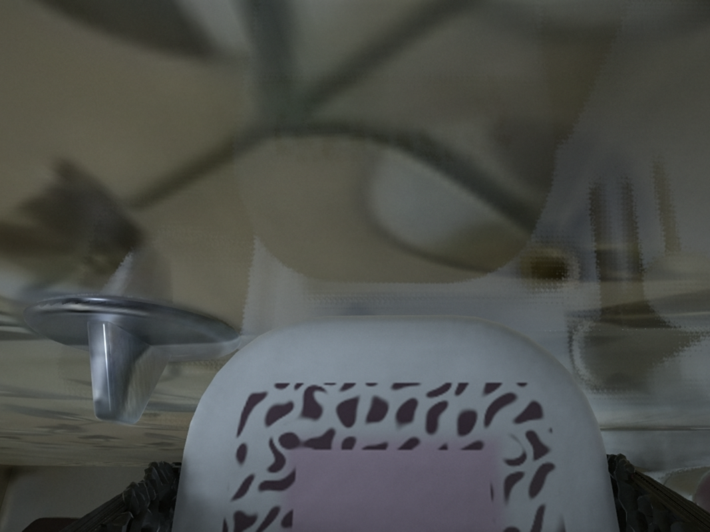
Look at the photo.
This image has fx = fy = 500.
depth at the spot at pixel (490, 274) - 0.10 meters
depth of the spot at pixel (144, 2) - 0.05 meters
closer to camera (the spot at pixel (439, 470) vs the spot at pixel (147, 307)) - the spot at pixel (439, 470)
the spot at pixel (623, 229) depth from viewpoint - 0.08 meters
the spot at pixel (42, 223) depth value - 0.09 meters
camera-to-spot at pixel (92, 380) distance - 0.13 meters
